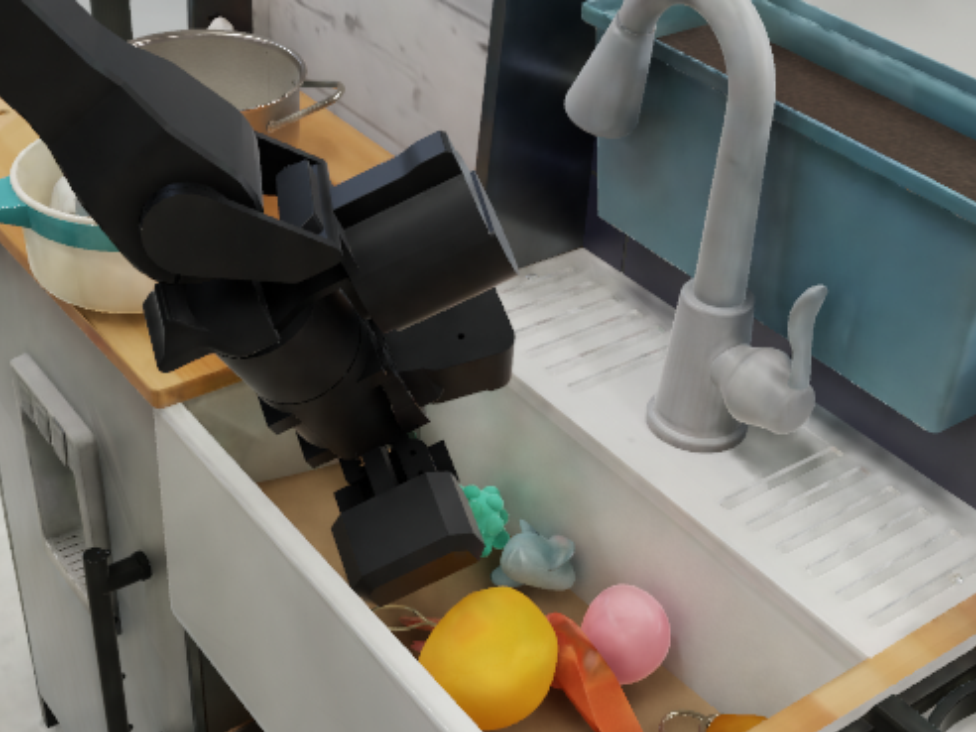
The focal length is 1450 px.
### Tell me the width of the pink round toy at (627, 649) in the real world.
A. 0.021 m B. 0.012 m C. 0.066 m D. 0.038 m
D

